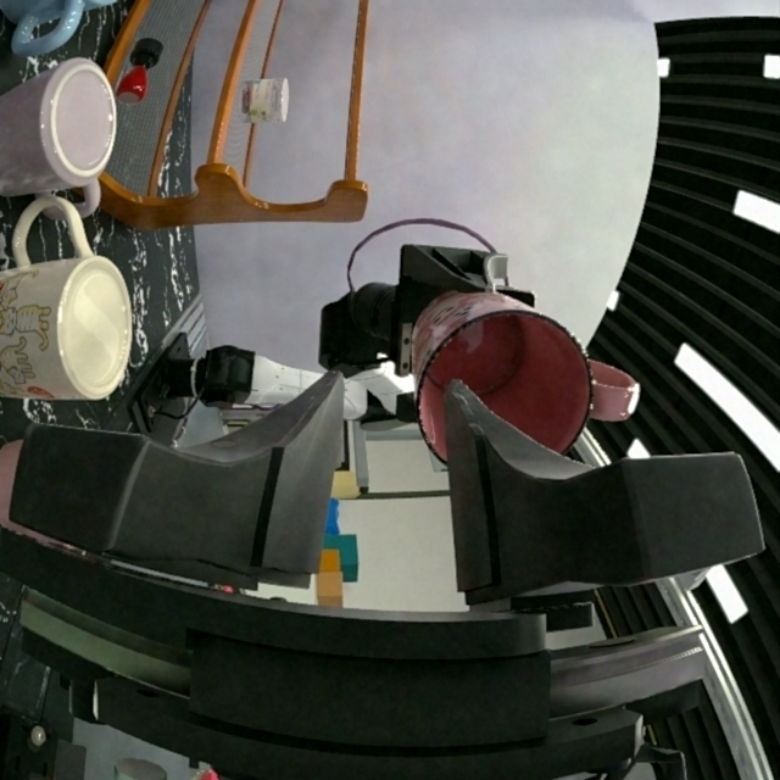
> What forward distance along the gripper's axis separates the fingertips from the clear plastic container near column 246, row 99, in centimeters?
36.3 cm.
> What forward distance along the gripper's axis separates the fingertips from the cream mug near column 60, row 300, in centimeters?
4.9 cm.
> What forward distance along the gripper's axis separates the fingertips from the spot at pixel column 32, row 311, in centimeters?
4.1 cm.
> What forward distance along the gripper's axis separates the fingertips from the spot at pixel column 109, row 372, in centimeters?
4.9 cm.
> What forward distance along the gripper's axis separates the fingertips from the spot at pixel column 116, row 349, in centimeters?
7.0 cm.
> What's the left-right separation from the fingertips to the spot at pixel column 109, row 372, in centimeters?
21.4 cm to the left.
> Should the TCP slide left or right to align with the spot at pixel column 32, row 311?
Left.
